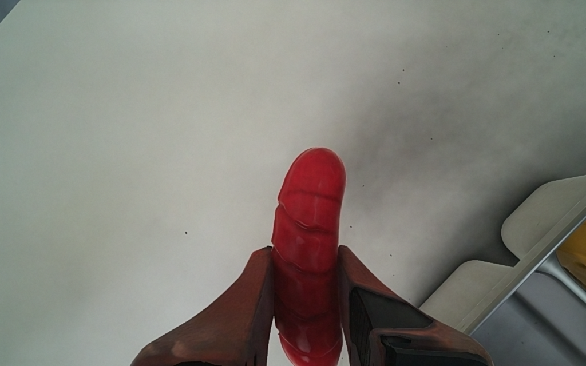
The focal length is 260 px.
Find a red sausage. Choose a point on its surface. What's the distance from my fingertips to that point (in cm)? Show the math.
Where the fingertips would meet: pixel (304, 264), depth ≈ 12.2 cm
Red sausage: pixel (324, 186), depth ≈ 10.2 cm
Ahead = object depth − fingertip depth = 10.2 − 12.2 = -2.0 cm
Right of the fingertips ≈ 0.7 cm
Down from the fingertips ≈ -3.6 cm
Total distance = √(ahead² + right² + down²) = √((-2.0)² + 0.7² + (-3.6)²) = 4.2 cm
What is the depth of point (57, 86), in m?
0.214
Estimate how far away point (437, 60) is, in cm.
19.9
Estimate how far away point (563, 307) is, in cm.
15.3
